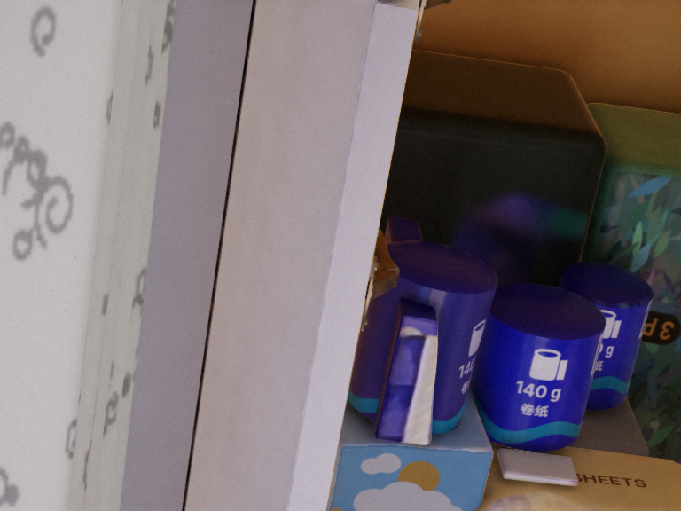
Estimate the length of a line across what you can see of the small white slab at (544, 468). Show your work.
Actual size ≈ 6.5 cm
Endpoints: (499, 463), (575, 472)
Size in the image = √((575 - 499)² + (472 - 463)²) = 77 px
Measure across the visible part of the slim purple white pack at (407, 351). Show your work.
Actual size ≈ 11.9 cm
Endpoints: (401, 442), (411, 300)
Size in the image = √((411 - 401)² + (442 - 300)²) = 142 px
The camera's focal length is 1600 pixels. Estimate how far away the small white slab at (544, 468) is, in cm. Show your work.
Depth = focal length · actual size / size in the image = 1600 · 6.5 / 77 = 135.1 cm
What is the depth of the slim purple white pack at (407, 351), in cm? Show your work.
Depth = focal length · actual size / size in the image = 1600 · 11.9 / 142 = 134.1 cm
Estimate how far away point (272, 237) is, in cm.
117.0
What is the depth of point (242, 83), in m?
1.71
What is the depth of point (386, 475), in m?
1.30
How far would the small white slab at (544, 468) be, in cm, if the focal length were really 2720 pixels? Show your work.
Depth = focal length · actual size / size in the image = 2720 · 6.5 / 77 = 229.6 cm
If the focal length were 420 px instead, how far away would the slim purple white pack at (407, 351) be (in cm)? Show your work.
Depth = focal length · actual size / size in the image = 420 · 11.9 / 142 = 35.2 cm
